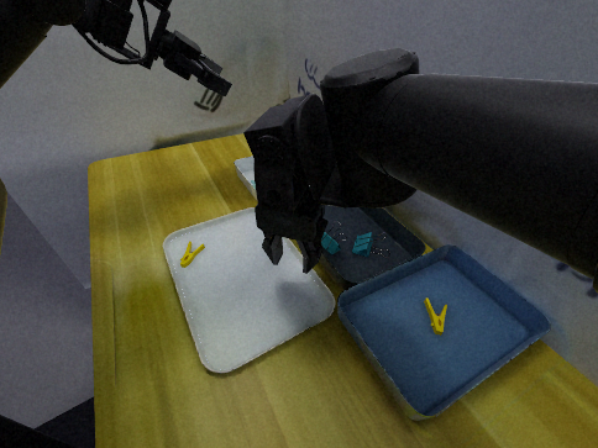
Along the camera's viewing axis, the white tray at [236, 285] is 487 millimetres out.
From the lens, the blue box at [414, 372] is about 393 millimetres away.
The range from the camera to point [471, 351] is 419 millimetres.
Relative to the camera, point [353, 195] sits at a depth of 274 millimetres.
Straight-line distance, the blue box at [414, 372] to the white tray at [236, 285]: 301 millimetres.
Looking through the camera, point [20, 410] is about 956 millimetres away.
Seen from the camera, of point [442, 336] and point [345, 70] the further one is point [442, 336].
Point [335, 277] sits 488 millimetres from the camera.
